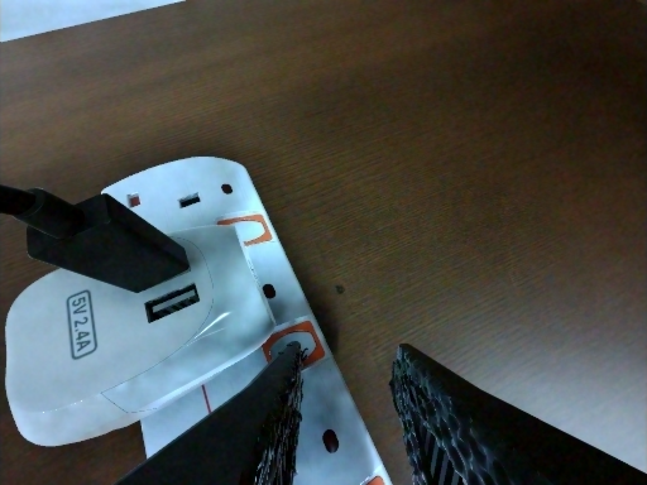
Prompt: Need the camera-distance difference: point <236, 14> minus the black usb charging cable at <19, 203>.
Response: Depth difference is 7.7 in.

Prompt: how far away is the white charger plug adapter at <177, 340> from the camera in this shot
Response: Roughly 2.7 in.

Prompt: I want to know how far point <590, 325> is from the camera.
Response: Maybe 5.1 in.

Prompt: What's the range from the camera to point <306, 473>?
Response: It's about 3.3 in away.

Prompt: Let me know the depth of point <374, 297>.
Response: Close to 5.3 in.

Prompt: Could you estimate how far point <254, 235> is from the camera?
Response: 4.9 in.

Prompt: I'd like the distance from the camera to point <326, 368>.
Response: Looks like 4.0 in.

